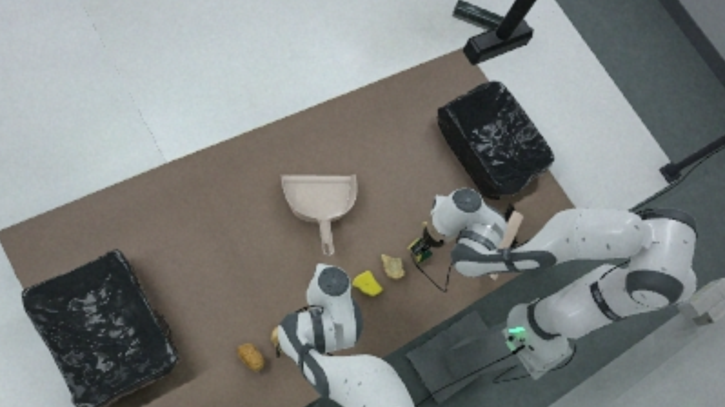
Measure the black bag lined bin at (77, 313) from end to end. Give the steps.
Actual size ≈ 33.1 cm
Edge pixels: (72, 271), (134, 390)
Size in pixels = √((134 − 72)² + (390 − 271)²) = 134 px
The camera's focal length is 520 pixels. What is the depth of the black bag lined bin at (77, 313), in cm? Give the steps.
Depth = focal length × actual size / size in pixels = 520 × 33.1 / 134 = 128.4 cm
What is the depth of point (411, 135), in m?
1.700
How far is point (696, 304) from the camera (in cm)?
216.8
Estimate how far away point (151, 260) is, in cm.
140.4
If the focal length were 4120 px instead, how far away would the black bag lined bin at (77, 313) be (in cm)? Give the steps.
Depth = focal length × actual size / size in pixels = 4120 × 33.1 / 134 = 1017.7 cm
